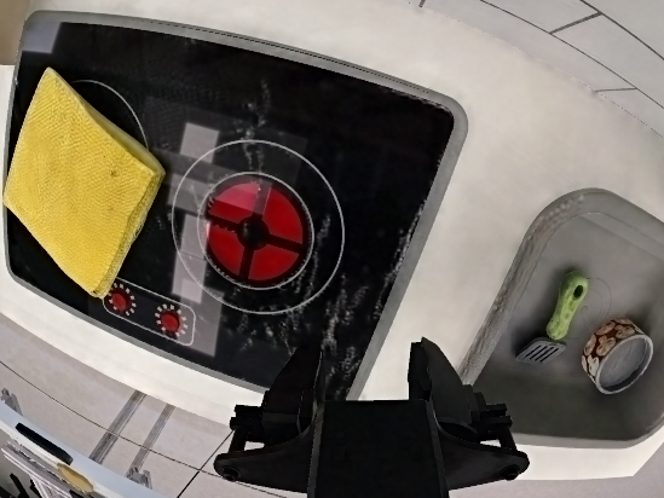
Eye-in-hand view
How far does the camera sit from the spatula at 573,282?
Its depth is about 23.1 centimeters.
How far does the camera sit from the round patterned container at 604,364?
Its depth is about 24.7 centimeters.
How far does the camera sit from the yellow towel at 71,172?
Its depth is about 16.6 centimeters.
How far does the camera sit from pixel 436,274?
Its depth is about 18.4 centimeters.
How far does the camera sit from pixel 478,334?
Its depth is about 19.3 centimeters.
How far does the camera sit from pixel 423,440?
Its depth is about 7.2 centimeters.
